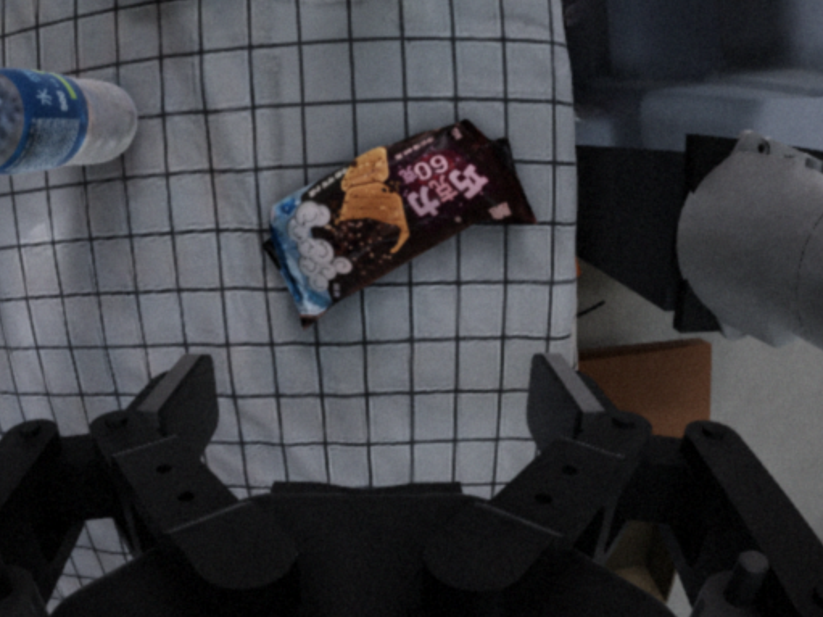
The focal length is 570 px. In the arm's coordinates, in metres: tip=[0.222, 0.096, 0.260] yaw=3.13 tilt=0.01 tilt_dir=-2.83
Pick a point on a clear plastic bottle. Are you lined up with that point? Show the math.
Clear plastic bottle: at (60, 111)
Where the gripper would land: (372, 233)
Offset right in the picture: about -0.181 m
Offset up in the picture: about 0.094 m
Picture right, in the arm's axes = (cos(yaw), sin(yaw)) = (cos(3.13), sin(3.13)) = (-1.000, 0.012)
Picture up, in the arm's axes = (-sin(yaw), cos(yaw)) = (-0.012, -1.000)
Move = offset right * picture right + offset up * picture up = -0.181 * (-1.000, 0.012) + 0.094 * (-0.012, -1.000) = (0.180, -0.096) m
New position = tip + move = (0.222, 0.096) + (0.180, -0.096) = (0.402, 0.000) m
Length of the move = sqrt(0.180^2 + (-0.096)^2) = 0.204 m
Lined up (within 0.02 m)? 0.204 >= 0.02, so no
